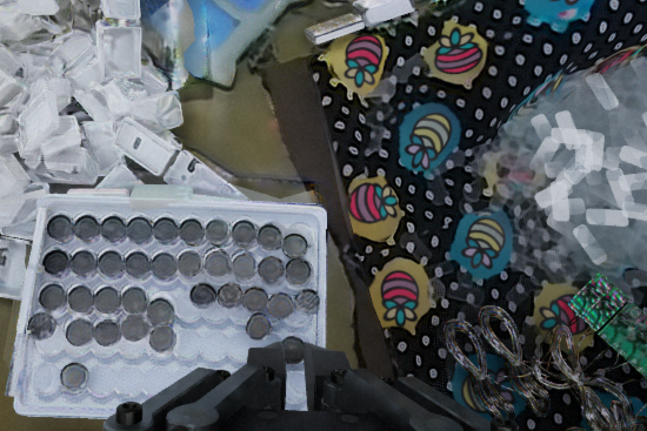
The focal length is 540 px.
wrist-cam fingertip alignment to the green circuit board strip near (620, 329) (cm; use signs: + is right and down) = [+15.3, -0.2]
